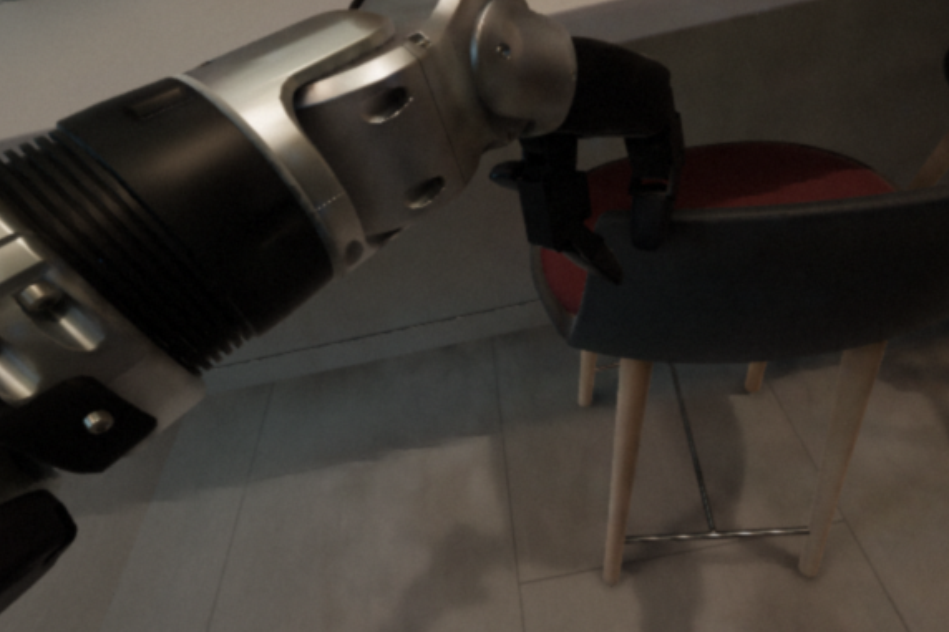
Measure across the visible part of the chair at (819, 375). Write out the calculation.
Real size ≈ 54.8 cm
Opposite edges: (810, 146), (826, 537)
Size in the image = √((826 - 810)² + (537 - 146)²) = 391 px
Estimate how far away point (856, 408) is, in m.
0.53
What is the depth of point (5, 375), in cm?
7.7
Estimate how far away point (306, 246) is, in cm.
11.0
